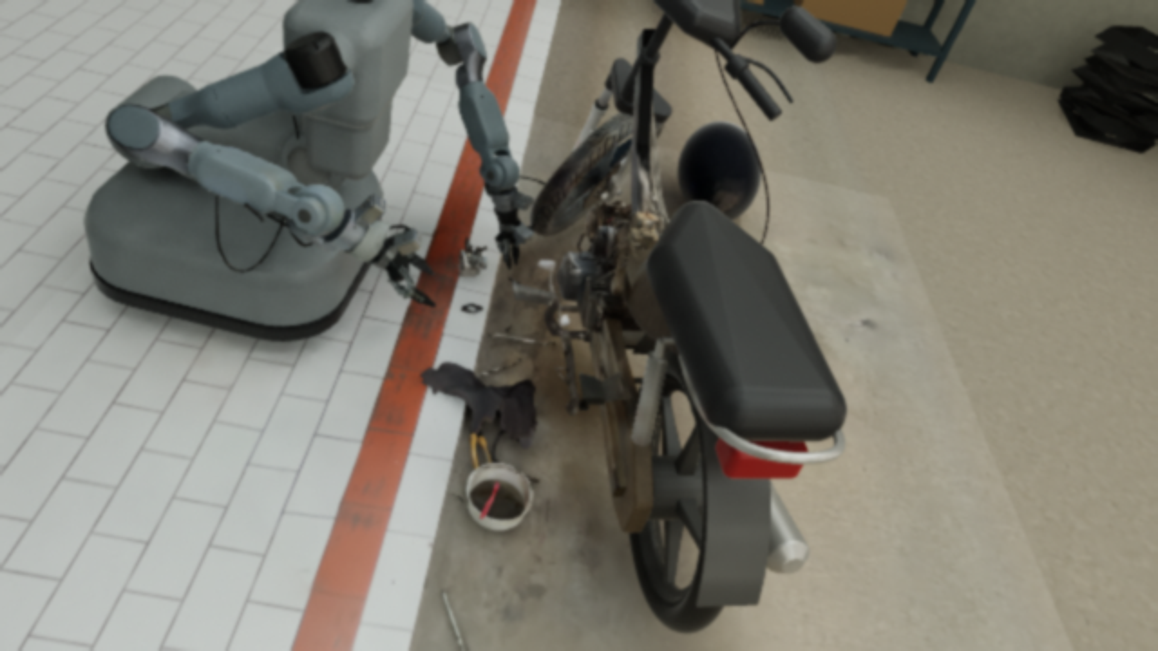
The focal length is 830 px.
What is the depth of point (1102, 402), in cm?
267.0
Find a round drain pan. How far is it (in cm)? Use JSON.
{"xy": [514, 489], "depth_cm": 190.5}
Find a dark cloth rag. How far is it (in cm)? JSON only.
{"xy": [469, 391], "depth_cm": 201.0}
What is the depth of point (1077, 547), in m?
2.16
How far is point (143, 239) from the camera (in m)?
1.83
